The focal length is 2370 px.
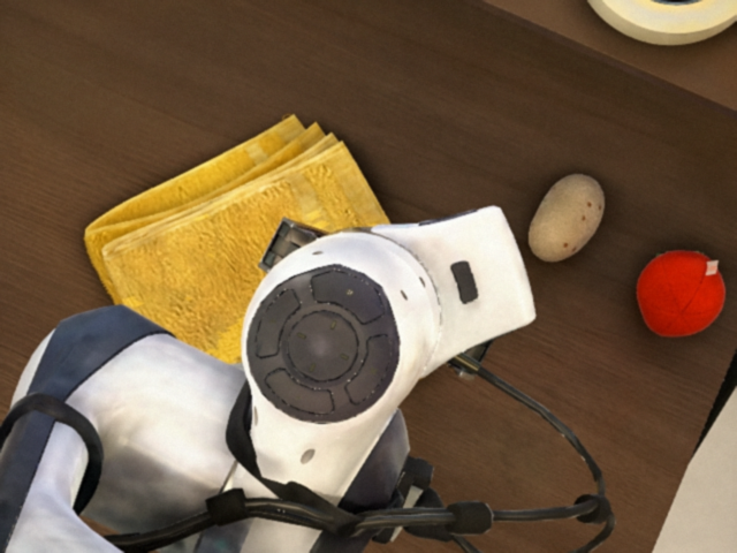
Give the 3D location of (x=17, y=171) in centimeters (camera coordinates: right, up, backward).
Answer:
(-22.1, 6.6, -149.3)

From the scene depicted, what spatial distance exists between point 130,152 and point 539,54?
269 mm

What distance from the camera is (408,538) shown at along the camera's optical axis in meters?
1.463

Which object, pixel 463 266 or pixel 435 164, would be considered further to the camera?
pixel 435 164

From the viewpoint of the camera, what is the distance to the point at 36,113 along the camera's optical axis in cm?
149.9

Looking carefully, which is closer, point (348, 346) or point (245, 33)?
point (348, 346)

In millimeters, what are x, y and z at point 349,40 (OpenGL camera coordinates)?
(-12, 151, -1516)

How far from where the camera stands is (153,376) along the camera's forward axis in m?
1.110

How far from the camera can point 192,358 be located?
112.8cm

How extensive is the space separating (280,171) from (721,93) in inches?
11.09

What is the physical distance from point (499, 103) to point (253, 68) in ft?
0.519

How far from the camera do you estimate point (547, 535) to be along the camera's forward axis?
146.6cm

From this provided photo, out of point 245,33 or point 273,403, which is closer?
point 273,403

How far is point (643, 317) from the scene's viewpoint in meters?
1.476

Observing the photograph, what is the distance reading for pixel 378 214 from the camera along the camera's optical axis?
147.9 cm

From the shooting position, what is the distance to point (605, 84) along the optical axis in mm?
1518

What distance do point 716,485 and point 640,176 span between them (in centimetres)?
74.6
